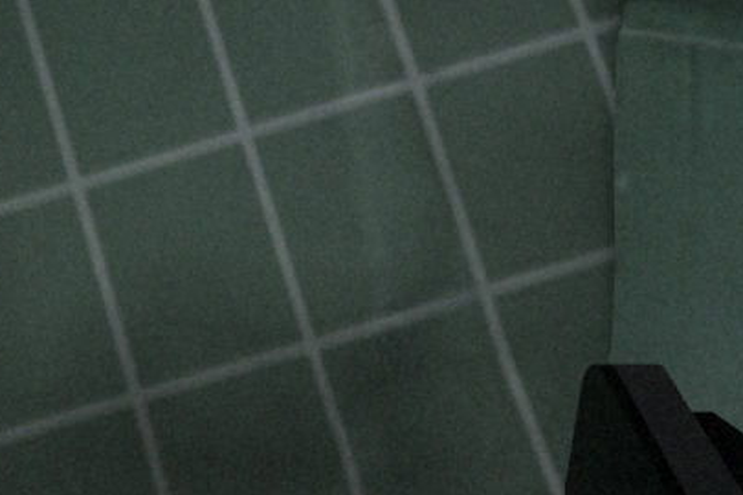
Prompt: how much further does the gripper need to advance to be level with point (384, 290)
Answer in a sentence.
Response: For the fingertips to be even with point (384, 290), the arm must advance 11.6 centimeters.

Prompt: What side-to-side motion aligns the claw with point (406, 255)? Answer in a sentence.
Response: To line the gripper up with point (406, 255), it needs to move 4.4 centimeters right.

Prompt: How far do the fingertips need to slide left or right to match up with point (384, 290)? Answer in a sentence.
Response: The lateral shift required before the jaws line up with point (384, 290) is 3.9 centimeters right.

